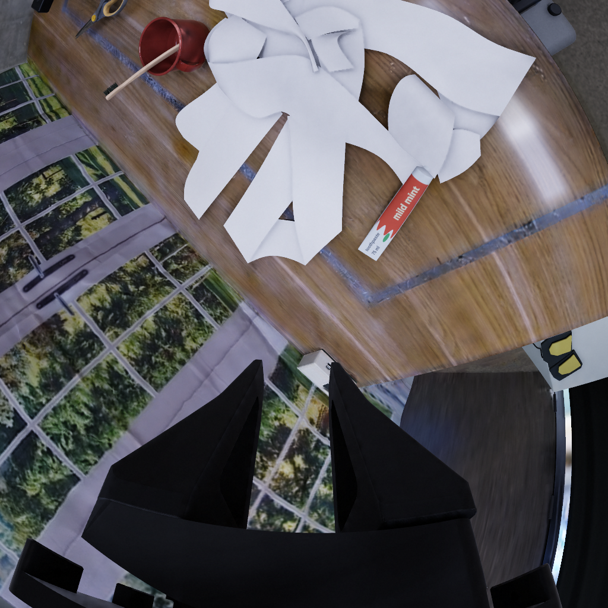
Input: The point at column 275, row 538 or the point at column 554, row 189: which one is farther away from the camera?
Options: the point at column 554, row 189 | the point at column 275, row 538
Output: the point at column 554, row 189
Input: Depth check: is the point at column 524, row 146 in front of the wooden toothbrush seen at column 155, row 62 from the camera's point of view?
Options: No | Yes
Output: Yes
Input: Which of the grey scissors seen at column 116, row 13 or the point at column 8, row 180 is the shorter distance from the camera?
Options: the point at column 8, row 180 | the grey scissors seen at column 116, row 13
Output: the grey scissors seen at column 116, row 13
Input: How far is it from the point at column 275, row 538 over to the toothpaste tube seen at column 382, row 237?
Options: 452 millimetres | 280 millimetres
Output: 452 millimetres
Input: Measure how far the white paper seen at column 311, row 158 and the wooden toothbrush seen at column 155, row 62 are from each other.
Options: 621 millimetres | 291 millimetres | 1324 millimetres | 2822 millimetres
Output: 291 millimetres
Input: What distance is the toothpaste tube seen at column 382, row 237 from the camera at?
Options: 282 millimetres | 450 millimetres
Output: 450 millimetres
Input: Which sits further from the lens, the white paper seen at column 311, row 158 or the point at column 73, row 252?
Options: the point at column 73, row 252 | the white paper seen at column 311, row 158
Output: the point at column 73, row 252
